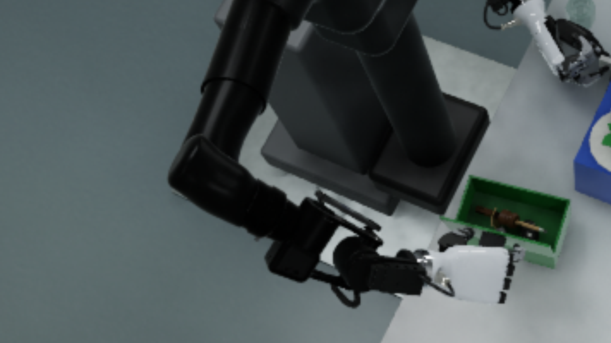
1. how far is point <462, 38> from point <145, 64> in real life
That's roughly 2.8ft.
2. Is point <217, 119> located more distant from the camera compared to point <93, 11>? Write 1 for yes and 0 for no.
0
3. How far would I have to move to get from point <62, 57> to point <0, 62> in a straight line?
Close to 0.6ft.
4. What's the z-distance of point <145, 64> from the camera?
Roughly 9.5ft.
5. From this vantage point, how far off is point <62, 57>?
9.7ft or so.
6. Could you check if point <462, 38> is closer to the camera than 3.8ft? Write 1 for yes and 0 for no.
0
7. Figure out whether point <0, 62> or point <550, 71> is nearer the camera.
It's point <550, 71>.
